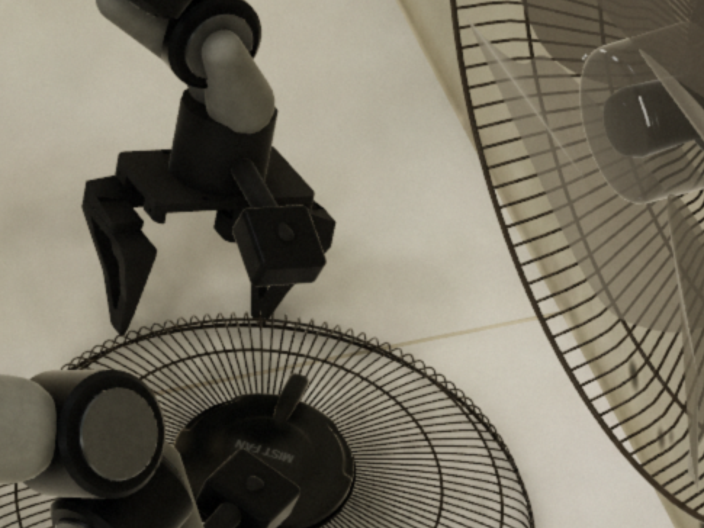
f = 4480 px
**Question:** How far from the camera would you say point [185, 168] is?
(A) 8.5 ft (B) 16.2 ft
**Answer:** (A) 8.5 ft

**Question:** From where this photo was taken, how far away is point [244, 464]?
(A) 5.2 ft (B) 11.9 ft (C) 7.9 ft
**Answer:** (C) 7.9 ft

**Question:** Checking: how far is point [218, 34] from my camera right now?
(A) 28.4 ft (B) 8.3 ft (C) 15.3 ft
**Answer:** (B) 8.3 ft

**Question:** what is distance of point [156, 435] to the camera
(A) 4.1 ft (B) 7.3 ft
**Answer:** (B) 7.3 ft

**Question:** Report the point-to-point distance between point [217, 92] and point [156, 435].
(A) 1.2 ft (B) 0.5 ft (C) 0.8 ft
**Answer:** (A) 1.2 ft

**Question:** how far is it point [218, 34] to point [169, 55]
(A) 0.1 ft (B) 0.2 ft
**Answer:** (A) 0.1 ft

